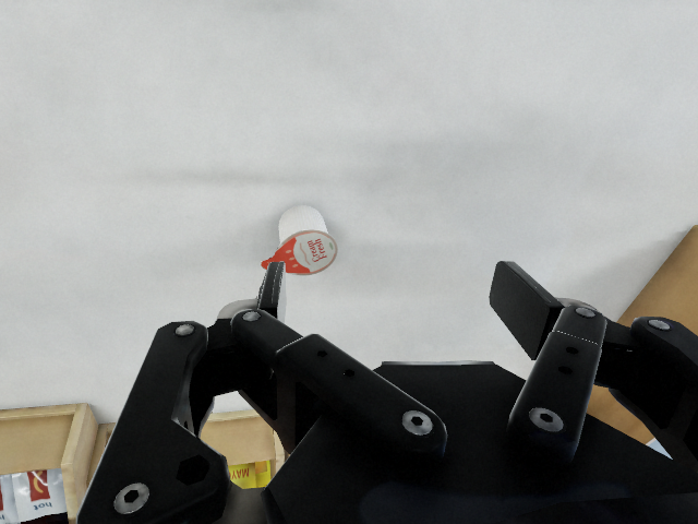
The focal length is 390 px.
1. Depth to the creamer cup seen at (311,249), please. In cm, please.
around 22.0 centimeters
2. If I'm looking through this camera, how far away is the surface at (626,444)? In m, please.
around 0.083 meters
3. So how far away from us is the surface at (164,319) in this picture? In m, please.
around 0.272 meters
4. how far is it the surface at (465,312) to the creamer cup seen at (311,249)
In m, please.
around 0.189 meters
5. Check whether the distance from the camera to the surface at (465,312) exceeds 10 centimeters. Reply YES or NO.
YES
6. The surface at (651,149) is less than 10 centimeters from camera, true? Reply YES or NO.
NO
